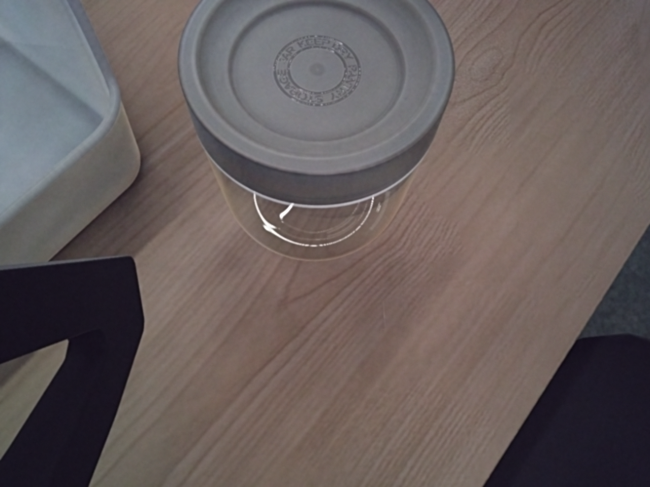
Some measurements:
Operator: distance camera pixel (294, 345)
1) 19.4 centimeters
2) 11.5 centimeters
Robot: 1
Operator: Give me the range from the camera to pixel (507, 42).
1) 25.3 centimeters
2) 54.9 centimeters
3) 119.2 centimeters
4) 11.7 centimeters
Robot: 1
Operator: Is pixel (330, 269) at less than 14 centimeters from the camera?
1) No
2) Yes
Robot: 1
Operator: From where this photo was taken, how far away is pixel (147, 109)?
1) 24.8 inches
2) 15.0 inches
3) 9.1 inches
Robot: 3
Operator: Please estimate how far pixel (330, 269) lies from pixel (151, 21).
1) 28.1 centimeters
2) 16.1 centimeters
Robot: 2
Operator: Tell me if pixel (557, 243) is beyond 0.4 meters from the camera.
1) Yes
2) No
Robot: 2
